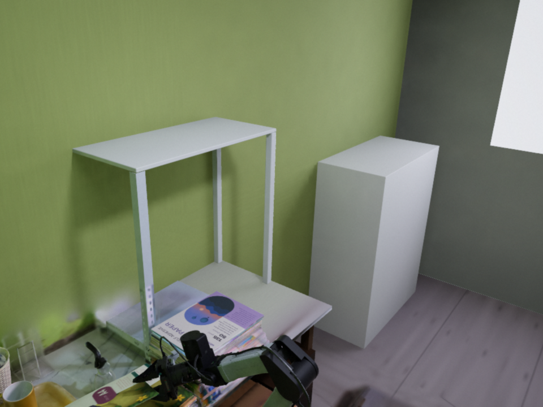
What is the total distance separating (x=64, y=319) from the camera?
1710 millimetres

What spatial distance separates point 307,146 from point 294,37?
637 mm

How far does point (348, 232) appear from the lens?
116.21 inches

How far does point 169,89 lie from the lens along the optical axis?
1.849m

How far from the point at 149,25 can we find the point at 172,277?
106.4 centimetres

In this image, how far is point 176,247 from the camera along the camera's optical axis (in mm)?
2098

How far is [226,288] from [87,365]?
26.79 inches

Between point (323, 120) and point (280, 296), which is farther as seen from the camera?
point (323, 120)

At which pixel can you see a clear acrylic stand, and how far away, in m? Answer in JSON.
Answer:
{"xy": [29, 372], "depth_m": 1.532}

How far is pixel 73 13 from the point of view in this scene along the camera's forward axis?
146.1cm

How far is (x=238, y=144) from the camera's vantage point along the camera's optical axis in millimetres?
2276

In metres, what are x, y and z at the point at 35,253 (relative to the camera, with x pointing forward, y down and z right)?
(1.553, 0.165, -0.781)

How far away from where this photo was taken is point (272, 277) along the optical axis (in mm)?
2849

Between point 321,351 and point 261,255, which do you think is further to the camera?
point 321,351

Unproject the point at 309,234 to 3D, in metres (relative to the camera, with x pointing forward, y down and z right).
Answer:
(3.094, 0.203, 0.246)

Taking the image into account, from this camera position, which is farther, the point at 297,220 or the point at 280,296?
the point at 297,220

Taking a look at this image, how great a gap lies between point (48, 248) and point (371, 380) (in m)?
2.082

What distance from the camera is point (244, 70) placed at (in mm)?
2181
